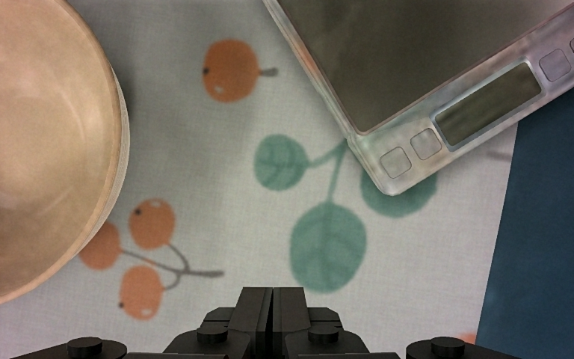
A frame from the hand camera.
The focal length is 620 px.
Question: How far must I translate sideways so my jaws align with pixel (13, 163)?
[A] 11.0 cm right [B] 11.0 cm left
Answer: [B]

Question: Across and up/down, how far is pixel (39, 49) from where the TCP is pointing?
[A] 9.6 cm right, 8.0 cm up [B] 9.6 cm right, 8.0 cm down [C] 9.6 cm left, 8.0 cm up [D] 9.6 cm left, 8.0 cm down
Answer: [C]

Question: The gripper tips — how far from pixel (297, 40)?
[A] 58.0 cm [B] 118.4 cm [C] 28.5 cm [D] 14.0 cm
Answer: [D]

Question: Tool tip moves 30 cm along its heading. Still short of pixel (13, 163) afterwards?
[A] No [B] Yes
Answer: [A]

Question: Distance the end effector must still advance to draw even with pixel (39, 49)?
[A] 25.6 cm [B] 11.9 cm [C] 5.5 cm
Answer: [B]

